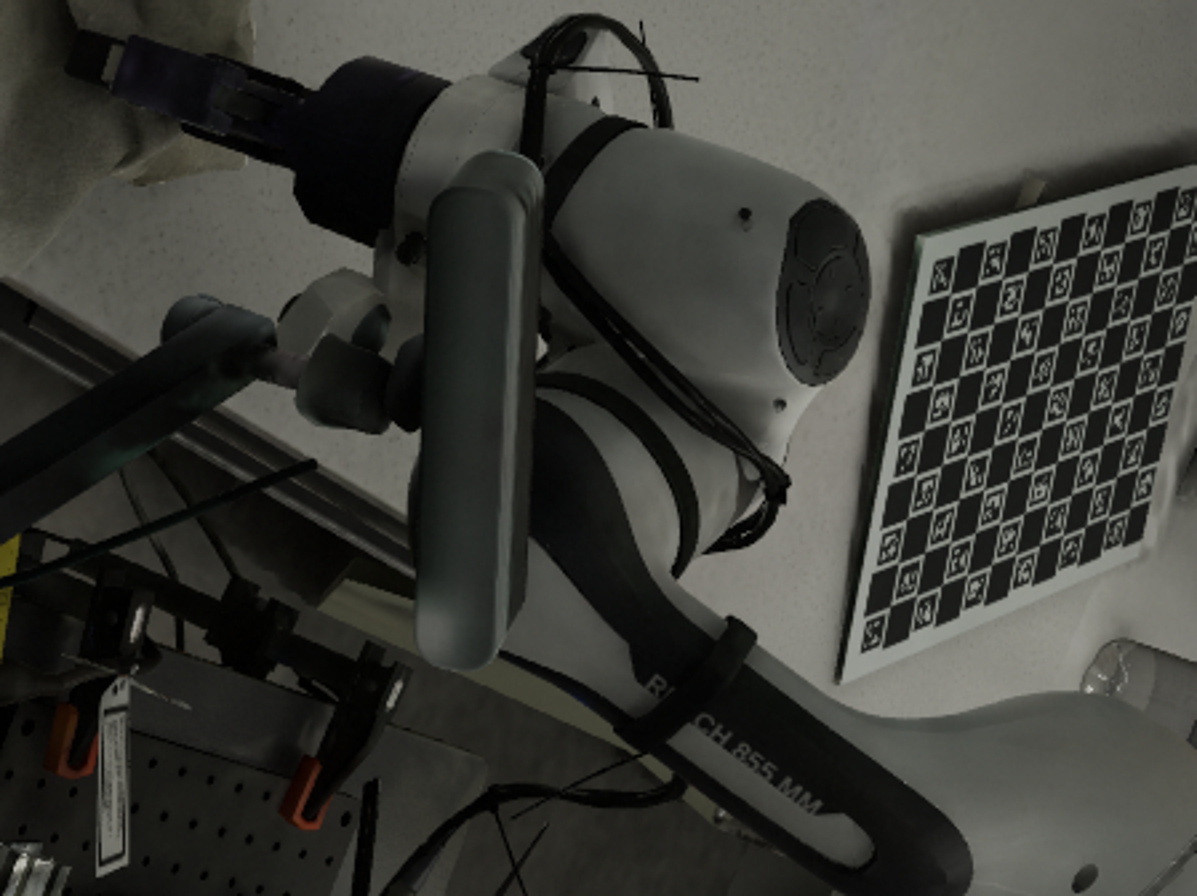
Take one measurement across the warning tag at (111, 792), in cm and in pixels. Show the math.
Real span ≈ 9.2 cm
Opposite edges: (111, 686), (111, 872)
Span in pixels = 872 − 686 = 186 px
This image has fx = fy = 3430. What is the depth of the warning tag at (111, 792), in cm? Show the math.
Distance from the camera = focal length × real span ÷ span in pixels = 3430 × 9.2 ÷ 186 = 169.7 cm
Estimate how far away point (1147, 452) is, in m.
2.392
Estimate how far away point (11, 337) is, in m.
1.782
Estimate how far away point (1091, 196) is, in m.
2.206
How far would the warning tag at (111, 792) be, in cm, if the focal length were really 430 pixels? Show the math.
Distance from the camera = focal length × real span ÷ span in pixels = 430 × 9.2 ÷ 186 = 21.3 cm
